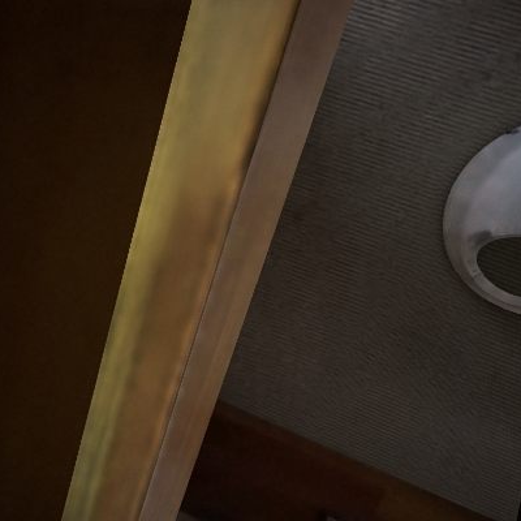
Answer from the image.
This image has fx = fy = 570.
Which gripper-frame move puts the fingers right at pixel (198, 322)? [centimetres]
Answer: Right 0.5 cm; up 1.2 cm; forward 2.5 cm
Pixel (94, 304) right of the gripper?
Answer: No
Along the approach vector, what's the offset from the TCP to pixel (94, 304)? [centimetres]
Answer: ~23.3 cm
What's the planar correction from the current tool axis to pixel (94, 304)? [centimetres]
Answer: Left 4.7 cm; down 7.0 cm
